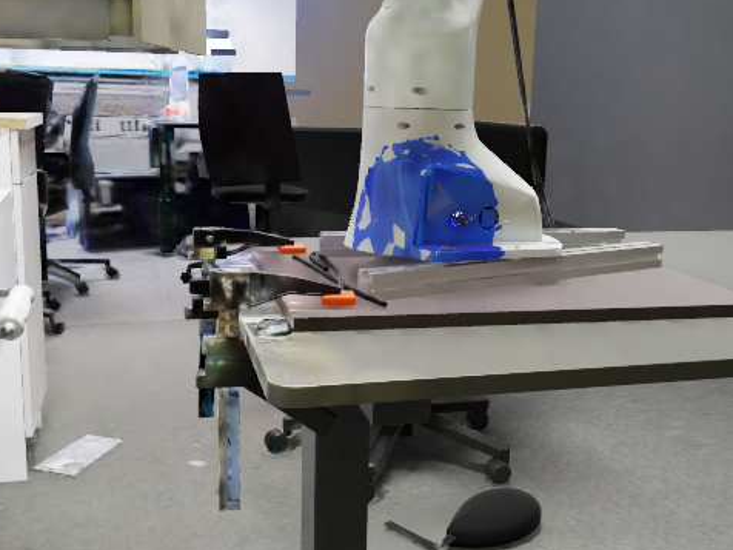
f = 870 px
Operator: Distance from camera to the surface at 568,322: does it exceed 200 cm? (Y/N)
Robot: N.
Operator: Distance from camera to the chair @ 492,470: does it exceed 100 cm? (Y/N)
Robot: Y.
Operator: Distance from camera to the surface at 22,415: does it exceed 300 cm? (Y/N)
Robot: N.
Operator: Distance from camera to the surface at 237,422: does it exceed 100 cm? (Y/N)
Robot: N.
